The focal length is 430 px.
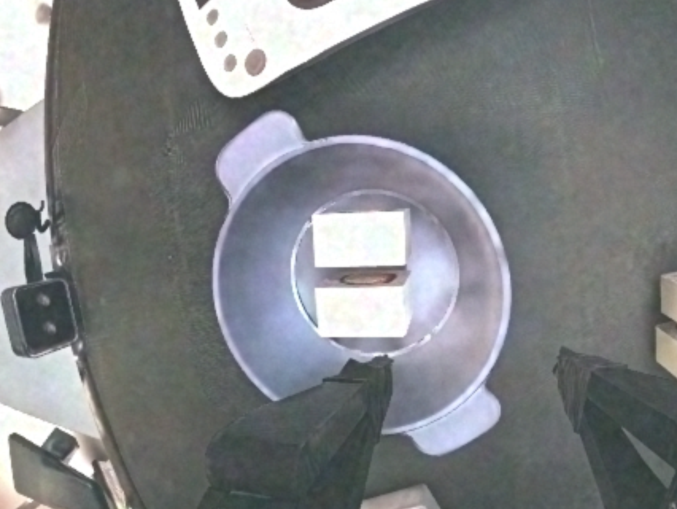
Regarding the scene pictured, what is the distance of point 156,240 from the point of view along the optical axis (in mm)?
244

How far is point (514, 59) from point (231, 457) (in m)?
0.20

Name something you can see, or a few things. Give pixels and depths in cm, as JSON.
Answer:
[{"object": "white sushi slice", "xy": [352, 310], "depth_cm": 17.5}]

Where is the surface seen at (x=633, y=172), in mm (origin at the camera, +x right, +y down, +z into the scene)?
(145, -41, 176)

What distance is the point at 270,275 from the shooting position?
209 millimetres

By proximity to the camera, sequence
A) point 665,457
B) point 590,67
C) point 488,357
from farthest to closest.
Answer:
point 590,67 > point 488,357 > point 665,457

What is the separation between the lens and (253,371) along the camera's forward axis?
0.18 metres

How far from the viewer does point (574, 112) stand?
7.09 inches

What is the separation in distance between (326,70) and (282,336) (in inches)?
5.22

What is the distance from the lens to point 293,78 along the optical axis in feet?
0.69

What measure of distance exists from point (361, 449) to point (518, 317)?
123mm

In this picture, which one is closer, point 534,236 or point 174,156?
point 534,236

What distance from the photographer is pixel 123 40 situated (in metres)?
0.23

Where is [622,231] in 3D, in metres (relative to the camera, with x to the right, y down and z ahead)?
(0.140, -0.011, 0.182)

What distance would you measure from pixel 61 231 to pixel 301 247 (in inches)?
7.38

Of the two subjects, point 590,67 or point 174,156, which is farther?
point 174,156

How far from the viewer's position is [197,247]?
23.8 centimetres

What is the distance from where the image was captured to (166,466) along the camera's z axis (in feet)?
0.90
